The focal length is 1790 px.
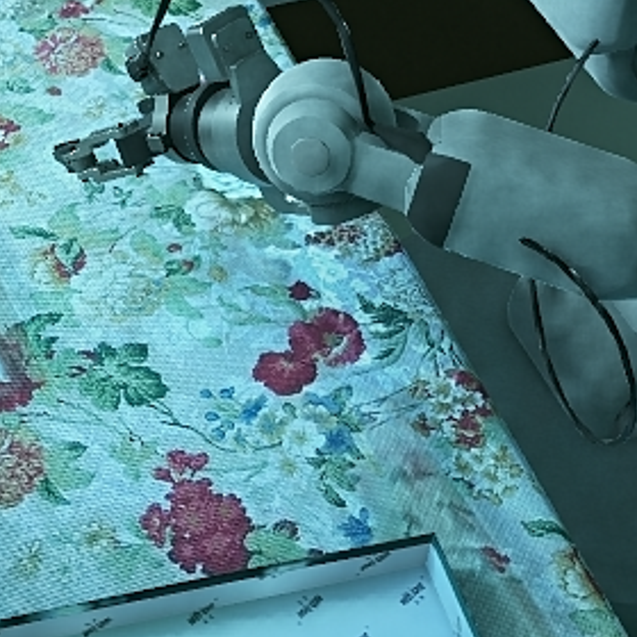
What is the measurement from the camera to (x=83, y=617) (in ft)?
4.11

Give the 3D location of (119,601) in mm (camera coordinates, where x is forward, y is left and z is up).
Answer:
(1253, 139, -196)

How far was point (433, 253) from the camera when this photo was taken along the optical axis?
2.08m

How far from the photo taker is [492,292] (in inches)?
80.00

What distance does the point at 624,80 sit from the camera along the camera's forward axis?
4.914 feet

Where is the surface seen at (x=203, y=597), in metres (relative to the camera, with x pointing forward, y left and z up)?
(1.279, 0.082, -0.196)

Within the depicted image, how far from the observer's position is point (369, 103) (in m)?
1.15

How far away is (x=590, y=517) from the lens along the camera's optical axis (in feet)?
6.01

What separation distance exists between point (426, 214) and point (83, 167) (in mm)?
313

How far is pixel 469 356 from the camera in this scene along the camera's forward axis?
1.96m

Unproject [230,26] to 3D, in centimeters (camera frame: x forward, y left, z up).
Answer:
(120.0, 5.9, 19.8)

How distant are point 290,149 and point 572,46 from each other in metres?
0.46

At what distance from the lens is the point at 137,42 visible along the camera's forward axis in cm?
128.3

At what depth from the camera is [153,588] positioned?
1.26 meters

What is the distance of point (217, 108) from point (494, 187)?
0.706 feet

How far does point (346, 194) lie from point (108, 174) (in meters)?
0.24
